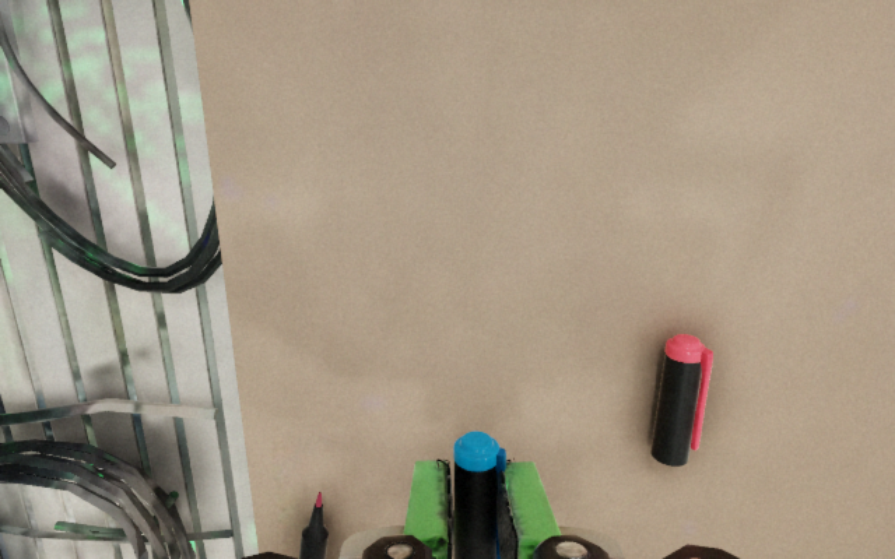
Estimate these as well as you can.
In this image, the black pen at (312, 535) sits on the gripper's left.
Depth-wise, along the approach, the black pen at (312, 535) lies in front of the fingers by 43 millimeters.
